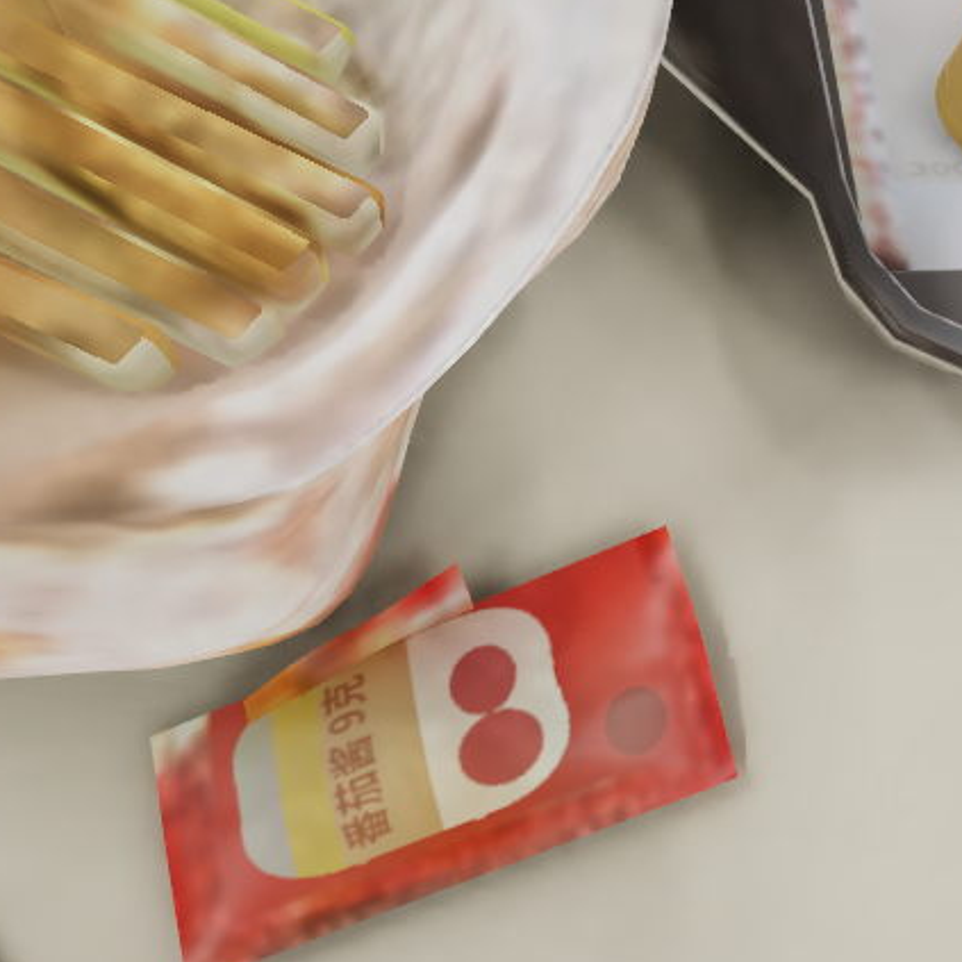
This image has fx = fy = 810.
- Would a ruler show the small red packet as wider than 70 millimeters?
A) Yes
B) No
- B)
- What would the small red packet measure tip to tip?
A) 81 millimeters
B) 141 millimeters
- A)
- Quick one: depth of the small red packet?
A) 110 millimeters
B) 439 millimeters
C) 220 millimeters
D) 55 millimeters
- A)
